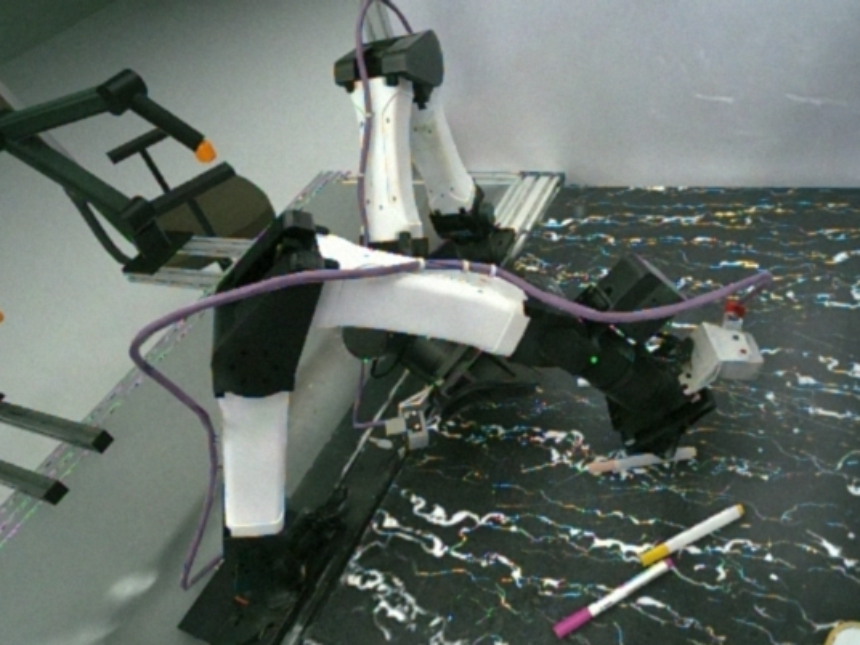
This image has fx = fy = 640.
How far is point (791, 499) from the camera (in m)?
0.678
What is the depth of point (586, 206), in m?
1.145
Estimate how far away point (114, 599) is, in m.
0.816
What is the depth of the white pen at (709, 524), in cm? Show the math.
Real span ≈ 9.2 cm
Edges: (667, 547), (742, 508)
Apparent span = √((742 - 667)² + (547 - 508)²) = 85 px
Depth = focal length · real span / apparent span = 640 · 9.2 / 85 = 69.3 cm
